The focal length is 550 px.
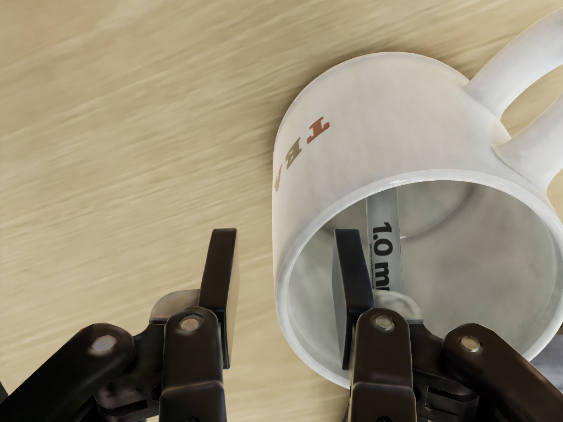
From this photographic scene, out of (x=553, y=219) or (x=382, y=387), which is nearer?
(x=382, y=387)

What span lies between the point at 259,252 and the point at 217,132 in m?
0.07

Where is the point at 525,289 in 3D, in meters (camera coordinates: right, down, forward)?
(0.083, 0.027, 0.187)

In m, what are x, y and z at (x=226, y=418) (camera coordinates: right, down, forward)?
(-0.010, 0.038, 0.100)

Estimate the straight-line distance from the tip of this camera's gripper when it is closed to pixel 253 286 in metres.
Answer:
0.13

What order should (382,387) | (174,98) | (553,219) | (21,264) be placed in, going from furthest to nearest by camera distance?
(21,264) → (174,98) → (553,219) → (382,387)

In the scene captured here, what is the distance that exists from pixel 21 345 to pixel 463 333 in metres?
0.28

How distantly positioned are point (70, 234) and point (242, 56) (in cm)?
13.0

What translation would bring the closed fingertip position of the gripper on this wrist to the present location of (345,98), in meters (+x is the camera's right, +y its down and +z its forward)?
(0.021, -0.053, 0.026)

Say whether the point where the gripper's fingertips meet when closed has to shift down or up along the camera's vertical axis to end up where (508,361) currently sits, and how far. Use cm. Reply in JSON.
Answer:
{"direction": "down", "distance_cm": 1.9}

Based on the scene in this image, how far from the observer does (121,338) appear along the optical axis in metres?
0.12

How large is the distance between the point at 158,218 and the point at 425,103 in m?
0.15

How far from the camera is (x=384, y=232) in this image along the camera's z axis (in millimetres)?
194

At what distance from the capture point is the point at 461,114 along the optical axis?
175 millimetres

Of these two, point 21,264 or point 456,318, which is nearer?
point 456,318

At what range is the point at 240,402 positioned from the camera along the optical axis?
1.115 ft

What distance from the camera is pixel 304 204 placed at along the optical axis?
16.3cm

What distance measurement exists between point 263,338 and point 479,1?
20.3cm

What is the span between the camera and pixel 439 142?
0.15 m

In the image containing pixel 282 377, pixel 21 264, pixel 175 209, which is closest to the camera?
pixel 175 209

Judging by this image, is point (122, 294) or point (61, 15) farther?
point (122, 294)

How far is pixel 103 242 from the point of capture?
0.28 m

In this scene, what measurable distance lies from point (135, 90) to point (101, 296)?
0.397 feet

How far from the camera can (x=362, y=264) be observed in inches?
5.85

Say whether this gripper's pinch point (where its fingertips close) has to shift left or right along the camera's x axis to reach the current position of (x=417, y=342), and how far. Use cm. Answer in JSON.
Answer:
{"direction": "right", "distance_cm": 3.0}

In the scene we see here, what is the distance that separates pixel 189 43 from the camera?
232 millimetres

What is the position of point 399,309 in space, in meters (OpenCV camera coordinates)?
(0.030, 0.024, 0.137)
